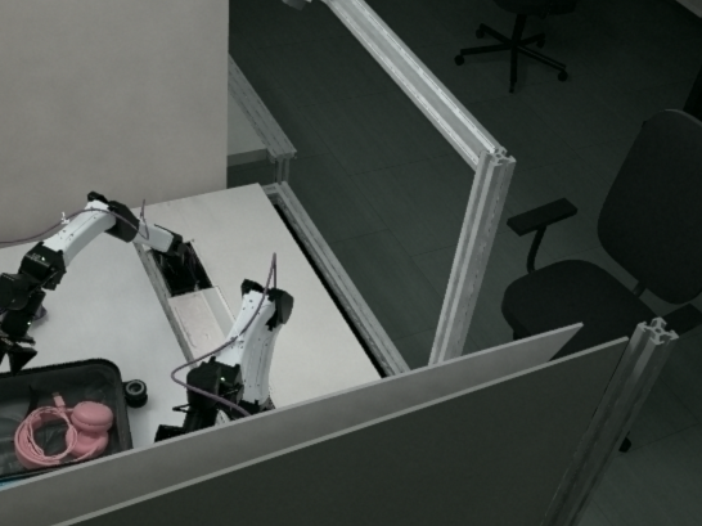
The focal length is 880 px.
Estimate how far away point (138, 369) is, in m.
2.24
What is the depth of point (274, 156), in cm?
294.4
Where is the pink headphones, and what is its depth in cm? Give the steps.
Pixel: (85, 426)
Edge pixels: (15, 436), (113, 418)
Size in pixels = sqrt((113 - 15)^2 + (436 - 418)^2) = 100 px
Actual size: about 21.1 cm
Depth = focal length * actual size / size in pixels = 880 * 21.1 / 100 = 185.7 cm
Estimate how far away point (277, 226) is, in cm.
265.4
